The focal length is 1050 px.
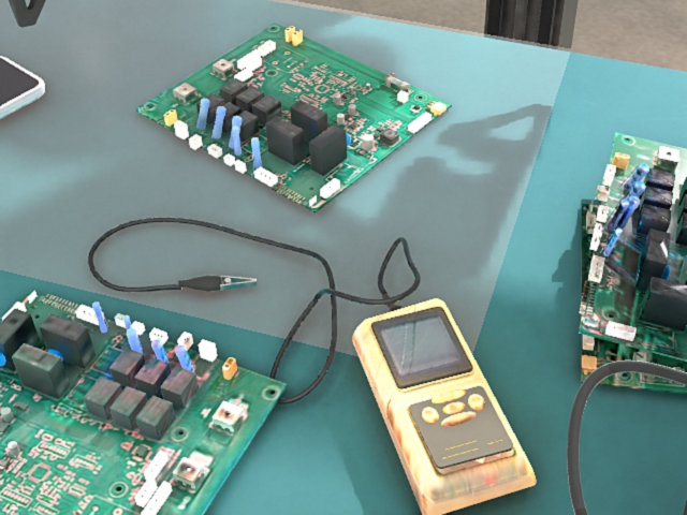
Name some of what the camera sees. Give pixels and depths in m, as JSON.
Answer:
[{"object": "yellow handheld meter", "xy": [442, 466], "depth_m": 0.583}, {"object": "black power cord", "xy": [597, 378], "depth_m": 0.454}, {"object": "black probe cable", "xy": [106, 283], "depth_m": 0.735}, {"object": "green circuit board", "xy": [278, 126], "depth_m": 0.810}, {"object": "black probe clip", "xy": [215, 281], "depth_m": 0.725}]

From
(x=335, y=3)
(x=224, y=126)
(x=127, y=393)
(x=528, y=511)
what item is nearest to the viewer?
(x=528, y=511)

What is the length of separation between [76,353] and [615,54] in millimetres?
1784

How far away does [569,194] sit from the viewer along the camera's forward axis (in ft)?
2.595

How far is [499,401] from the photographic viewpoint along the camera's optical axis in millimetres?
655

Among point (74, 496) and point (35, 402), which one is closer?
point (74, 496)

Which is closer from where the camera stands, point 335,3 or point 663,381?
point 663,381

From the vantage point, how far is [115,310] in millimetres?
721

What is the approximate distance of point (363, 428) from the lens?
64.4 centimetres

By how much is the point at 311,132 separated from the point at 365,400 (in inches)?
10.08

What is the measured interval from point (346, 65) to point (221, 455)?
16.25 inches

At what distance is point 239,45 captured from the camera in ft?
3.091

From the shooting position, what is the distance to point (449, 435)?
59.8 cm

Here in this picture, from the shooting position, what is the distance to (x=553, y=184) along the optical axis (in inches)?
31.51

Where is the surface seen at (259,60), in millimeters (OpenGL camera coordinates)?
(-74, 172, -914)

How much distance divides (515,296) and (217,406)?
0.218 m

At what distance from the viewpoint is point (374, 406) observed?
656 millimetres

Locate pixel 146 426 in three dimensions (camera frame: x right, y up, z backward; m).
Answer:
(-0.119, -0.102, -0.630)
